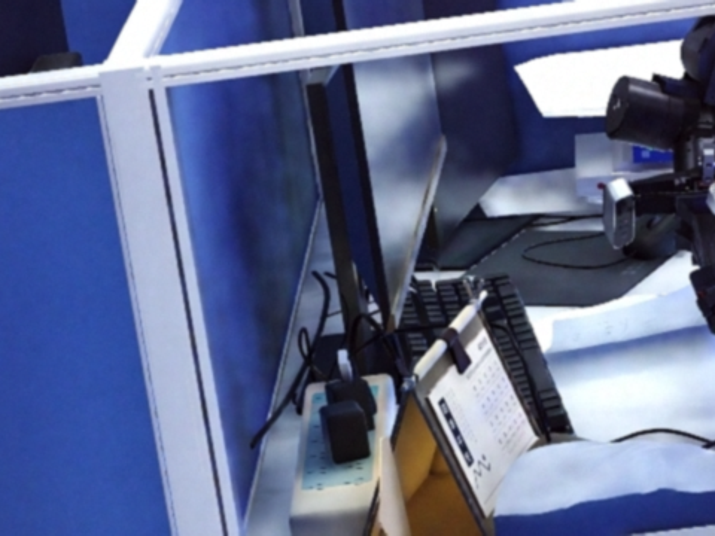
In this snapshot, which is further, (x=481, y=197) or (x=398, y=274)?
(x=481, y=197)

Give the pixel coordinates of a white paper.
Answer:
[565, 325]

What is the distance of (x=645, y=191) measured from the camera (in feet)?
11.43

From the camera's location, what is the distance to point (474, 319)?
3.15 m

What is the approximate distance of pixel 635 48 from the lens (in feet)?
13.40

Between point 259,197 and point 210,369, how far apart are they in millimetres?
669

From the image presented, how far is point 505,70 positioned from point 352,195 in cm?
92.0

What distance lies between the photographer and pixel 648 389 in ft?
11.02

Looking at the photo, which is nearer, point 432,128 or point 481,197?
point 432,128

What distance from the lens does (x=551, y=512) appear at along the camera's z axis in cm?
300.1

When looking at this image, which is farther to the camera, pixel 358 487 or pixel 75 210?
pixel 358 487

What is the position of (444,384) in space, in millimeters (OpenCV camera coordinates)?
(72, 96, 3039)

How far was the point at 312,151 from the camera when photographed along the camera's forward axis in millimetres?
4156

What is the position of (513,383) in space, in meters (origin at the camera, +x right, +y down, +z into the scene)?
(0.134, 0.099, 3.176)

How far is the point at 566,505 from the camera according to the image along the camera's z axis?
3002mm

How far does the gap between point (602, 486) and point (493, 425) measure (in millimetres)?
133

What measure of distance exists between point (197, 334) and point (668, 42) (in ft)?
4.20

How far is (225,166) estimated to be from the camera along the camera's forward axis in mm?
3357
